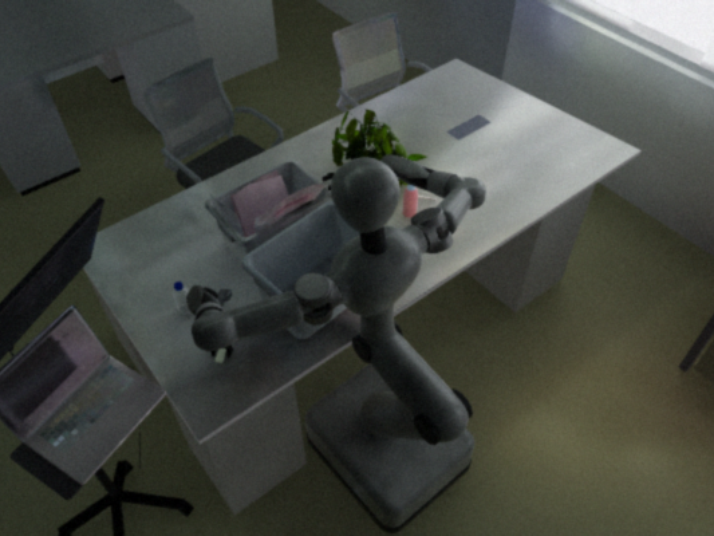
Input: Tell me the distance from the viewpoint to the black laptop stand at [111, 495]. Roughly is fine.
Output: Maybe 2.6 meters.
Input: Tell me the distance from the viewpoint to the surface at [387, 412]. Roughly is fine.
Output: Maybe 2.4 meters.
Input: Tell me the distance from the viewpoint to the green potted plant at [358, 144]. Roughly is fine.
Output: Maybe 2.8 meters.
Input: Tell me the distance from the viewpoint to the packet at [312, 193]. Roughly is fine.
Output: Maybe 2.5 meters.
